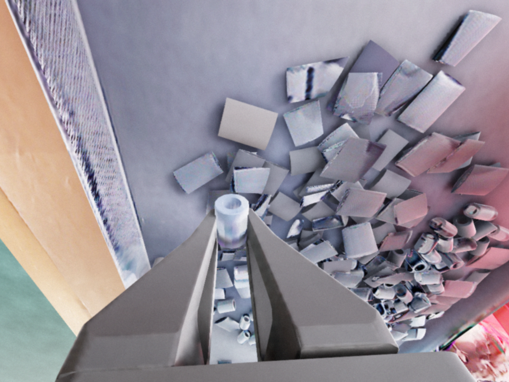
(1) sideways offset the small cylinder near (429, 240) vs gripper
Solution: Right 178 millimetres.
(2) What lateral offset do the fingertips have to make up to be aligned with the small rectangular plate near (319, 224)?
Solution: Right 74 millimetres.
(3) How far must the end effector move forward until its tips are level with the small rectangular plate near (319, 224)?
Solution: 44 millimetres.
(4) How far past the fingertips, in the pointing direction, is the small cylinder near (429, 240)?
Solution: 41 millimetres.
